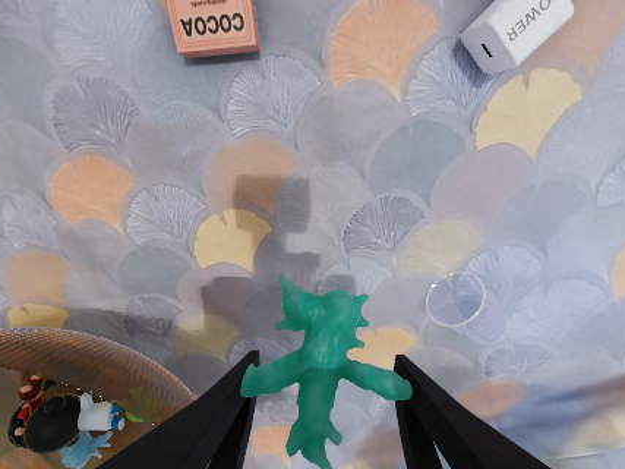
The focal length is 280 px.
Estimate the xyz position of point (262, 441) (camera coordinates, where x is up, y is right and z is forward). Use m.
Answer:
(-0.202, -0.049, 0.270)

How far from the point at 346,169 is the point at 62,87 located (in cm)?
16.6

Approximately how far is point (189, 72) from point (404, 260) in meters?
0.177

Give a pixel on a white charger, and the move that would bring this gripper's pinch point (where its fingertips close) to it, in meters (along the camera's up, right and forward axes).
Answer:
(489, 46), offset (0.139, 0.079, 0.027)

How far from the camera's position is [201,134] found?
165mm

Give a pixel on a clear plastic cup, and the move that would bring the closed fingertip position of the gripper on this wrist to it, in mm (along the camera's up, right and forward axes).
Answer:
[480,329], offset (-9, 101, 72)

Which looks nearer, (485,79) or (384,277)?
(485,79)

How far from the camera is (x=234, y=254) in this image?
194mm

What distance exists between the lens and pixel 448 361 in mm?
222

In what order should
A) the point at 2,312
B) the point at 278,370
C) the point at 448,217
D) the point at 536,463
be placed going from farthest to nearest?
the point at 2,312 > the point at 448,217 > the point at 278,370 > the point at 536,463

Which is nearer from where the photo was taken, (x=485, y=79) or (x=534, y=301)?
(x=485, y=79)

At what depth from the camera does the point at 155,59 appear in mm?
148

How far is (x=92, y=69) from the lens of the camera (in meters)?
0.147

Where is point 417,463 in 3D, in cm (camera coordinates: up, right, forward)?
(-6.6, 3.0, 8.1)

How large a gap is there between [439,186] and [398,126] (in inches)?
1.84

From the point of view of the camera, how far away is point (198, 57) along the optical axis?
0.150m

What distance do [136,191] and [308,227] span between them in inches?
4.46

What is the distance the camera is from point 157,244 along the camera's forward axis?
0.616ft

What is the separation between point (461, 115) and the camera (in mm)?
163
